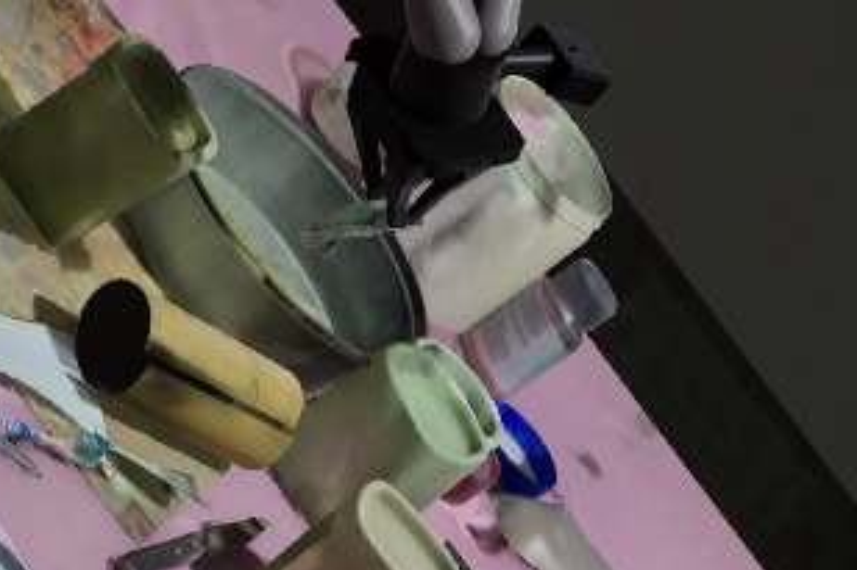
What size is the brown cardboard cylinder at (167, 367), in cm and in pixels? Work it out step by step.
Real size ≈ 14.7 cm
Edge pixels: (80, 317), (293, 439)
Size in pixels = √((293 - 80)² + (439 - 317)²) = 245 px
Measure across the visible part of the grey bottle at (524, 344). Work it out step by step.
Real size ≈ 5.3 cm
Edge pixels: (498, 308), (545, 372)
Size in pixels = √((545 - 498)² + (372 - 308)²) = 79 px
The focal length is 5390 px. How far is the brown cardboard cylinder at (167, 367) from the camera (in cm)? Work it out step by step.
Distance from the camera = focal length × real size / size in pixels = 5390 × 14.7 / 245 = 323.4 cm
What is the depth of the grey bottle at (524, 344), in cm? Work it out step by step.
Distance from the camera = focal length × real size / size in pixels = 5390 × 5.3 / 79 = 361.6 cm
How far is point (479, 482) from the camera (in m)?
3.399
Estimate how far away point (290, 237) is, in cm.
344.1
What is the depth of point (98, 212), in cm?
315.7
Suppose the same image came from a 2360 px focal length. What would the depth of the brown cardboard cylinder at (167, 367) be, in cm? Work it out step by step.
Distance from the camera = focal length × real size / size in pixels = 2360 × 14.7 / 245 = 141.6 cm
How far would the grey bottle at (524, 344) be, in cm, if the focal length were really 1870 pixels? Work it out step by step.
Distance from the camera = focal length × real size / size in pixels = 1870 × 5.3 / 79 = 125.5 cm
